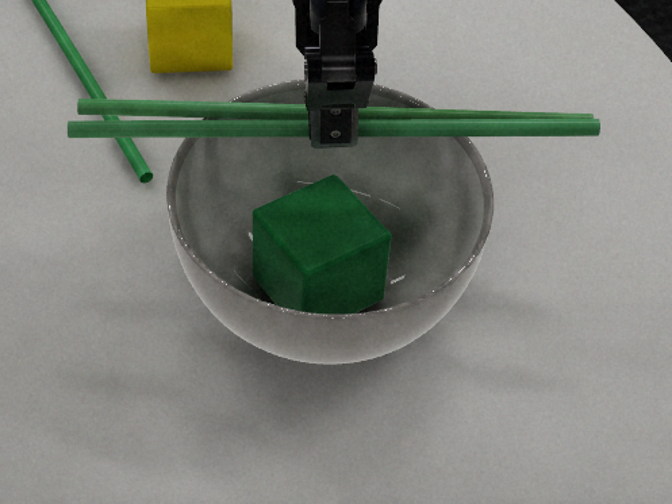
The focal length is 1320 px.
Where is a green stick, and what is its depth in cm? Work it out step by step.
Location: (256, 126)
Endpoints: (67, 129), (308, 129)
Size in the image = 308 − 67 = 241 px
Actual size ≈ 11.1 cm
Distance from the camera = focal length × actual size / size in the image = 1320 × 11.1 / 241 = 60.8 cm
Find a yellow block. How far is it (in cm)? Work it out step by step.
Location: (203, 24)
Endpoints: (146, 18), (232, 18)
Size in the image = 232 − 146 = 86 px
Actual size ≈ 5.0 cm
Distance from the camera = focal length × actual size / size in the image = 1320 × 5.0 / 86 = 76.7 cm
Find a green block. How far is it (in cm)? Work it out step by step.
Location: (299, 266)
Endpoints: (252, 244), (390, 244)
Size in the image = 390 − 252 = 138 px
Actual size ≈ 6.8 cm
Distance from the camera = focal length × actual size / size in the image = 1320 × 6.8 / 138 = 65.0 cm
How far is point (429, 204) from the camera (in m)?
0.674
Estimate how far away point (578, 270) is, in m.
0.690
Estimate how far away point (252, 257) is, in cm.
68.2
